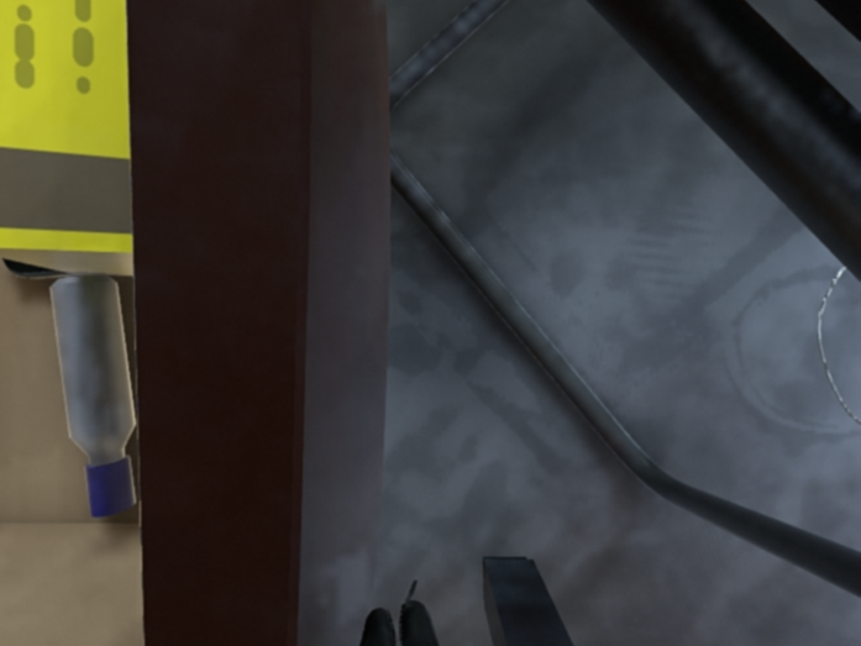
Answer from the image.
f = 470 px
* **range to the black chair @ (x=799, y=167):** 11.3 centimetres
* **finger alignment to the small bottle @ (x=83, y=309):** Left: 13.5 centimetres; up: 1.8 centimetres
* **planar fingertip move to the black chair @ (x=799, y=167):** Right: 9.7 centimetres; up: 8.0 centimetres
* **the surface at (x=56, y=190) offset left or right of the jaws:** Left: 8.7 centimetres
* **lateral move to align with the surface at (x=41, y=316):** Left: 17.4 centimetres
